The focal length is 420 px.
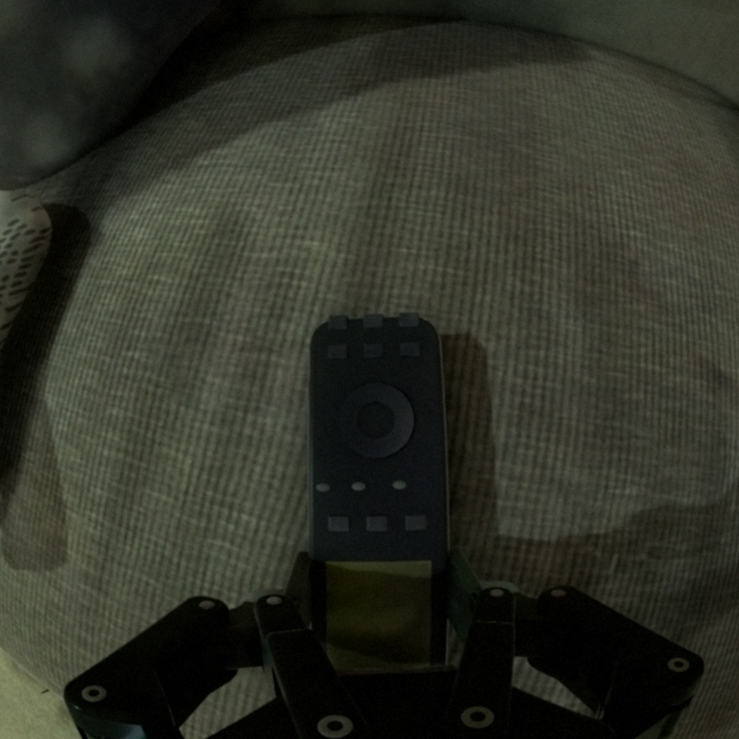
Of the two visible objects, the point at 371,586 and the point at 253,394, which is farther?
the point at 253,394

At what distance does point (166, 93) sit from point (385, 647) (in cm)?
39.8

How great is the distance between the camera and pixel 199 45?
28.0 centimetres

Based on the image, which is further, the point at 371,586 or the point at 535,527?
the point at 535,527

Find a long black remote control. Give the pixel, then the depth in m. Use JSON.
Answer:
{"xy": [365, 452], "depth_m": 0.150}

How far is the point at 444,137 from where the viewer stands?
225 mm

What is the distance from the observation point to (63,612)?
177mm

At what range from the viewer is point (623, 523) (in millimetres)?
168

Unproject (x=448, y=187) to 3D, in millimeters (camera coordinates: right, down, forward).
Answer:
(45, -102, 216)

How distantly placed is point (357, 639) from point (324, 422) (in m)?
0.085

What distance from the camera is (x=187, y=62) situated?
27.4 cm

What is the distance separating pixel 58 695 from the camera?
169 millimetres

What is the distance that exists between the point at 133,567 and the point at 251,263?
0.587 feet

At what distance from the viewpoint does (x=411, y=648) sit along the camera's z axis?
0.132m

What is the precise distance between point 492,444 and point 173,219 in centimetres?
22.3

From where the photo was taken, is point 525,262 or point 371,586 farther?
point 525,262

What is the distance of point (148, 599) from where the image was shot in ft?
0.582

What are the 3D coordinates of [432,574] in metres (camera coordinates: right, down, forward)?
(0.023, 0.075, 0.139)
